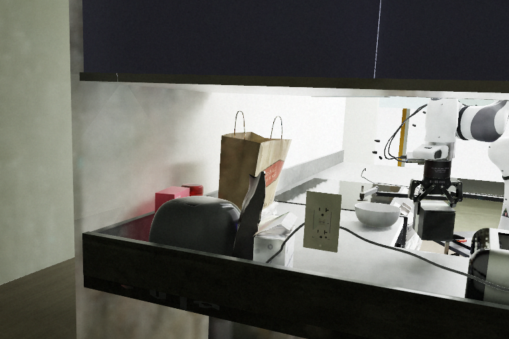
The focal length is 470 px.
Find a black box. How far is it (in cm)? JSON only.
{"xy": [441, 214], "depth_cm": 132.4}
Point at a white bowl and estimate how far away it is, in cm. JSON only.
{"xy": [376, 219], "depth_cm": 170.1}
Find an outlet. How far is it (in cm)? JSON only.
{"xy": [315, 231], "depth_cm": 91.6}
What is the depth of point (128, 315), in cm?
135.4
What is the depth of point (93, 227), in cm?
117.5
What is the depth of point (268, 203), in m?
1.70
